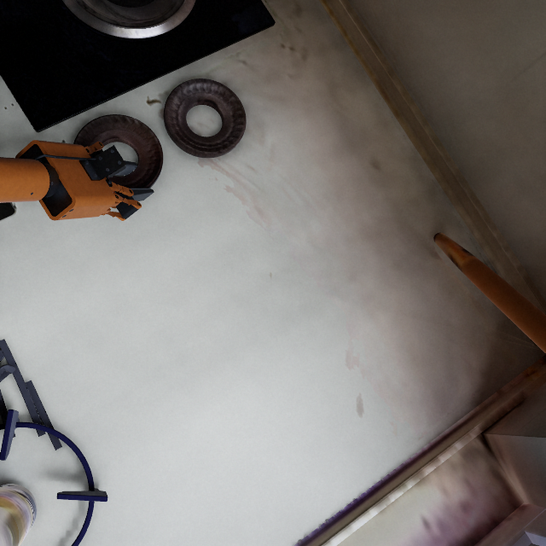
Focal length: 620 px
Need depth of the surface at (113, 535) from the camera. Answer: 30.3 inches
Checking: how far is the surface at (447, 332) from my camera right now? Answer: 37.3 inches
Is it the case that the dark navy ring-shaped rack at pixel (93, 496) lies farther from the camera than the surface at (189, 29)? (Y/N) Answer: N
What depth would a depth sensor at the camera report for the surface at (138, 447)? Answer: 31.4 inches
